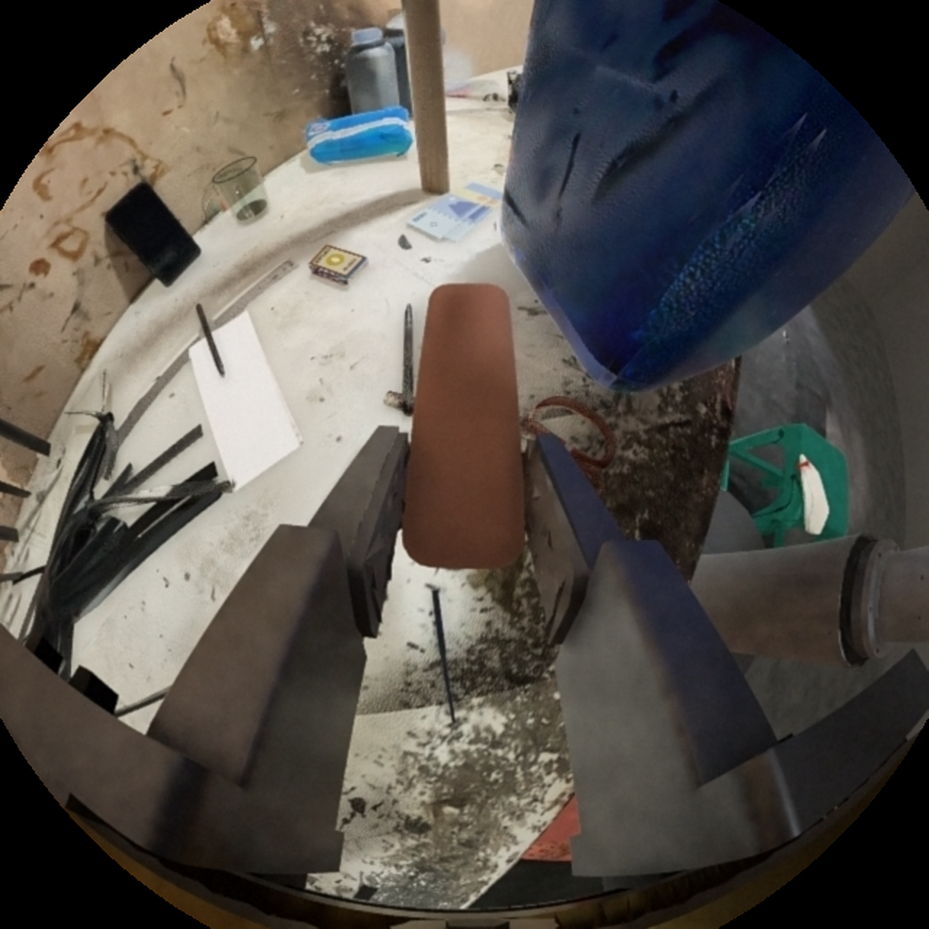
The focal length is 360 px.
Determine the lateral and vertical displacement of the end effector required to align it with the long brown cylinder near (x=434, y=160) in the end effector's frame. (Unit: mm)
38 mm left; 202 mm up

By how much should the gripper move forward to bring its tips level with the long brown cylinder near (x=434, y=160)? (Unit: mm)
approx. 399 mm

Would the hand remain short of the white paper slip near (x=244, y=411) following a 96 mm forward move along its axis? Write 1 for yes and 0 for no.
1

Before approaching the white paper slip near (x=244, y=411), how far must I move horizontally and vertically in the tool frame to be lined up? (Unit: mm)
201 mm left; 57 mm down

